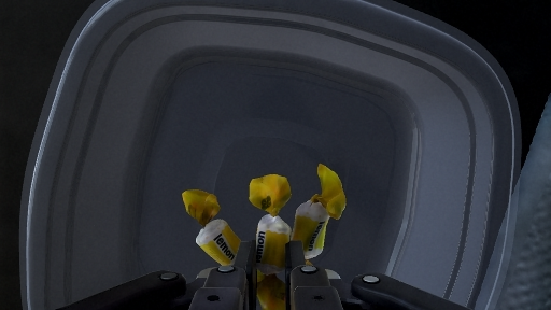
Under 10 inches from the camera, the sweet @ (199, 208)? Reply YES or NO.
YES
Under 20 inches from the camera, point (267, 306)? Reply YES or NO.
YES
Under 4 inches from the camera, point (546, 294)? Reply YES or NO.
NO
